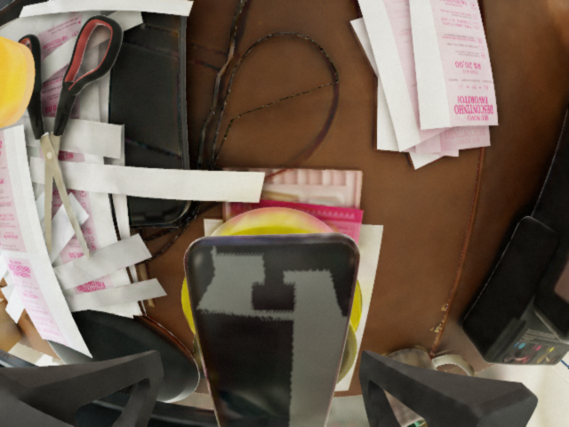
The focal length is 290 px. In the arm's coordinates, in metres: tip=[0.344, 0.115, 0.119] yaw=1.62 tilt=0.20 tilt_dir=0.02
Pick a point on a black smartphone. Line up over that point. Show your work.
Black smartphone: at (273, 378)
Where the gripper would land: (261, 337)
Offset right in the image ≈ 0.005 m
Offset up in the image ≈ -0.032 m
Image right, in the arm's axes = (cos(yaw), sin(yaw)) = (cos(1.62), sin(1.62)) = (-0.049, 0.999)
Image up, in the arm's axes = (-sin(yaw), cos(yaw)) = (-0.999, -0.049)
Move = offset right × image right + offset up × image up = 0.005 × (-0.049, 0.999) + (-0.032) × (-0.999, -0.049) = (0.032, 0.007) m
Goal = tip + move = (0.344, 0.115) + (0.032, 0.007) = (0.376, 0.122) m
Length of the move = √(0.032² + 0.007²) = 0.033 m
Lined up before the move (within 0.02 m)? 0.033 ≥ 0.02, so no
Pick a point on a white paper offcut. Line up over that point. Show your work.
White paper offcut: at (220, 188)
Where the gripper would land: (261, 337)
Offset right in the image ≈ -0.036 m
Offset up in the image ≈ 0.054 m
Image right, in the arm's axes = (cos(yaw), sin(yaw)) = (cos(1.62), sin(1.62)) = (-0.049, 0.999)
Image up, in the arm's axes = (-sin(yaw), cos(yaw)) = (-0.999, -0.049)
Move = offset right × image right + offset up × image up = -0.036 × (-0.049, 0.999) + 0.054 × (-0.999, -0.049) = (-0.052, -0.039) m
Goal = tip + move = (0.344, 0.115) + (-0.052, -0.039) = (0.292, 0.076) m
Length of the move = √((-0.052)² + (-0.039)²) = 0.065 m
Lined up before the move (within 0.02 m)? 0.065 ≥ 0.02, so no
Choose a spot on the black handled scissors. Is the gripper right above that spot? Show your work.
Black handled scissors: at (68, 83)
Where the gripper would land: (261, 337)
Offset right in the image ≈ -0.150 m
Offset up in the image ≈ 0.143 m
Image right, in the arm's axes = (cos(yaw), sin(yaw)) = (cos(1.62), sin(1.62)) = (-0.049, 0.999)
Image up, in the arm's axes = (-sin(yaw), cos(yaw)) = (-0.999, -0.049)
Move = offset right × image right + offset up × image up = -0.150 × (-0.049, 0.999) + 0.143 × (-0.999, -0.049) = (-0.136, -0.157) m
Goal = tip + move = (0.344, 0.115) + (-0.136, -0.157) = (0.208, -0.042) m
Length of the move = √((-0.136)² + (-0.157)²) = 0.208 m
Lined up (within 0.02 m)? 0.208 ≥ 0.02, so no
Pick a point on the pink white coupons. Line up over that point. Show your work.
Pink white coupons: at (396, 36)
Where the gripper would land: (261, 337)
Offset right in the image ≈ 0.096 m
Offset up in the image ≈ 0.173 m
Image right, in the arm's axes = (cos(yaw), sin(yaw)) = (cos(1.62), sin(1.62)) = (-0.049, 0.999)
Image up, in the arm's axes = (-sin(yaw), cos(yaw)) = (-0.999, -0.049)
Move = offset right × image right + offset up × image up = 0.096 × (-0.049, 0.999) + 0.173 × (-0.999, -0.049) = (-0.178, 0.087) m
Goal = tip + move = (0.344, 0.115) + (-0.178, 0.087) = (0.166, 0.202) m
Length of the move = √((-0.178)² + 0.087²) = 0.198 m
Lined up before the move (within 0.02 m)? 0.198 ≥ 0.02, so no
